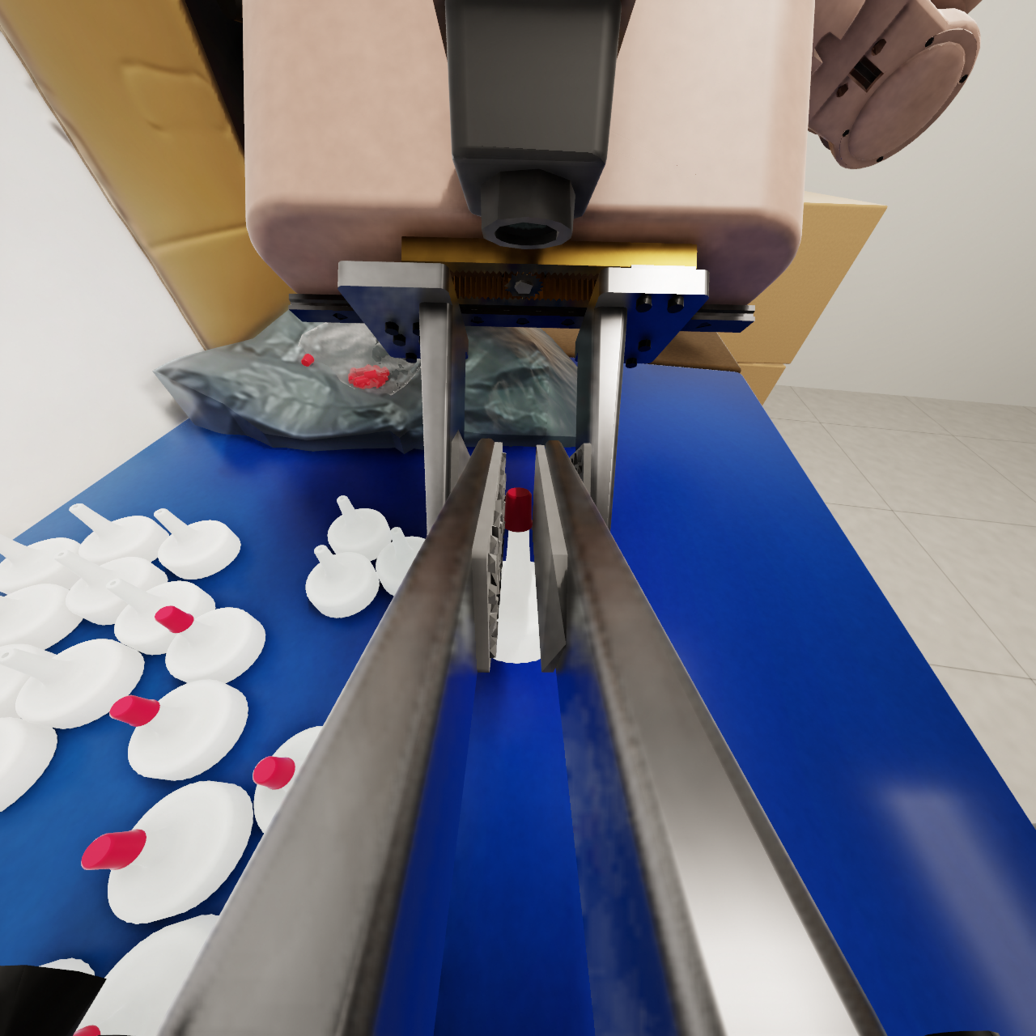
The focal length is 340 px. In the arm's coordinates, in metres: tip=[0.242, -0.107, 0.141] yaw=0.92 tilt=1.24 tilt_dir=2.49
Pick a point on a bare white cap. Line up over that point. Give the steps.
Bare white cap: pixel (341, 574)
Where the gripper would land: (513, 625)
Offset right in the image: about -0.087 m
Offset up in the image: about 0.023 m
Image right, in the arm's axes = (cos(yaw), sin(yaw)) = (cos(0.92), sin(0.92)) = (0.606, 0.796)
Image up, in the arm's axes = (-sin(yaw), cos(yaw)) = (-0.796, 0.606)
Move = offset right * image right + offset up * image up = -0.087 * (0.606, 0.796) + 0.023 * (-0.796, 0.606) = (-0.071, -0.055) m
Target = tip + move = (0.242, -0.107) + (-0.071, -0.055) = (0.171, -0.162) m
Distance to move = sqrt((-0.071)^2 + (-0.055)^2) = 0.090 m
Lined up to begin with (within 0.02 m)? 0.090 >= 0.02, so no
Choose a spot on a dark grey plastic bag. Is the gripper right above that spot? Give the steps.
Dark grey plastic bag: pixel (239, 374)
Where the gripper would land: (513, 625)
Offset right in the image: about -0.223 m
Offset up in the image: about 0.196 m
Image right, in the arm's axes = (cos(yaw), sin(yaw)) = (cos(0.92), sin(0.92)) = (0.606, 0.796)
Image up, in the arm's axes = (-sin(yaw), cos(yaw)) = (-0.796, 0.606)
Move = offset right * image right + offset up * image up = -0.223 * (0.606, 0.796) + 0.196 * (-0.796, 0.606) = (-0.291, -0.059) m
Target = tip + move = (0.242, -0.107) + (-0.291, -0.059) = (-0.049, -0.166) m
Distance to move = sqrt((-0.291)^2 + (-0.059)^2) = 0.297 m
Lined up (within 0.02 m)? 0.297 >= 0.02, so no
